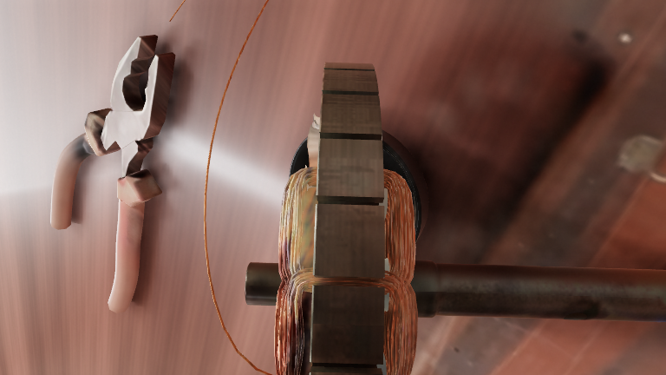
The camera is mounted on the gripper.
Work out how far pixel (374, 239) is from the camera's viewpoint. Give it in cm. Roughly 8.7 centimetres.
hey which is further back, the slotted disc at (327, 284) or pixel (624, 291) Pixel (624, 291).
pixel (133, 141) or pixel (534, 269) nearer to camera Pixel (534, 269).
Would the pliers at (131, 109) be farther from the viewpoint than pixel (137, 265)? No.
What depth does the camera see pixel (323, 364) at in cm? Roughly 9.4 centimetres.
What distance is pixel (377, 119) from the camera at in cm? Roughly 10.0 centimetres.
Length of the straight line joining the slotted disc at (327, 284) and the pliers at (131, 109) in cm? Roughly 20.3 centimetres.
